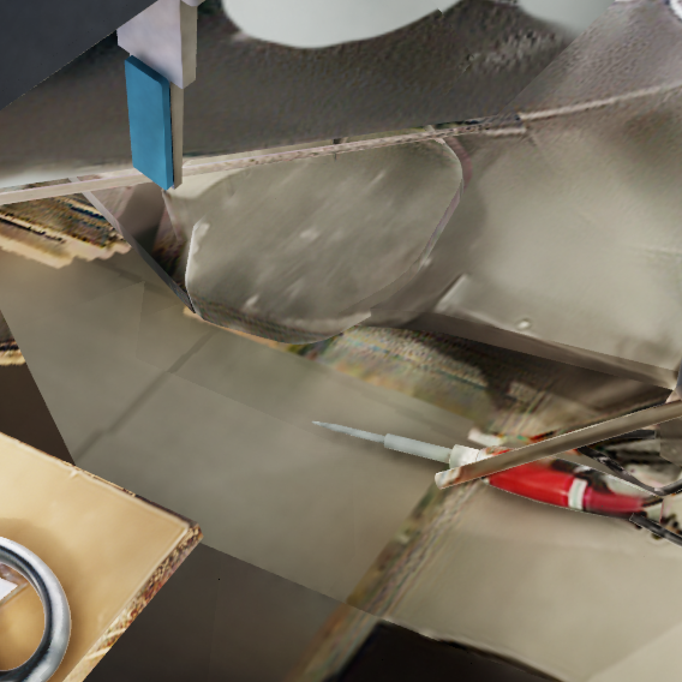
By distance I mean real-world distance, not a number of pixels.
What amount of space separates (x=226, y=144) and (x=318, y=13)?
91mm

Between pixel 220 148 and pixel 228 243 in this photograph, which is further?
pixel 228 243

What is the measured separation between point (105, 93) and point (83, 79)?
0.02m

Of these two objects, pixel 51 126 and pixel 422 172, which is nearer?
pixel 51 126

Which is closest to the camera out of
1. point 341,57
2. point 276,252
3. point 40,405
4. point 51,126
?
point 51,126

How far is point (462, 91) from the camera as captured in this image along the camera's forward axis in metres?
0.86

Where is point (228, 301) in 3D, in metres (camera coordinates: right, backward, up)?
(-0.068, -0.800, 0.024)

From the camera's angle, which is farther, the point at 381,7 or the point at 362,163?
the point at 362,163

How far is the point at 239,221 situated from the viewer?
2.758ft

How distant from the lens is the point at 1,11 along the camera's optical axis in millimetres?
295

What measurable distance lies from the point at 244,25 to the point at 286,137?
7.9cm

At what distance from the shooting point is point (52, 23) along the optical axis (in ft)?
1.02

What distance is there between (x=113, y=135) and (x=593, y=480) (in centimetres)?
32.5

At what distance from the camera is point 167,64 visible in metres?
0.39

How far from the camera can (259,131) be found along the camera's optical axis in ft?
2.34

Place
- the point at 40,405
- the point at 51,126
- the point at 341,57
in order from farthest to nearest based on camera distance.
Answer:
the point at 341,57
the point at 40,405
the point at 51,126

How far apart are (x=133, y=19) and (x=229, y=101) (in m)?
0.30

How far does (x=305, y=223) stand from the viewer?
82.8 cm

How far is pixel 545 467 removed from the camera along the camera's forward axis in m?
0.75

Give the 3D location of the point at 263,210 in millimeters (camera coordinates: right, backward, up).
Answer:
(-50, -844, 83)

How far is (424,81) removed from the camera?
2.695 feet

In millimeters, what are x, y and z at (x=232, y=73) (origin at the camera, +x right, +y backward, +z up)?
(-56, -680, 138)

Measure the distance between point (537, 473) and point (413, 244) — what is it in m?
0.16
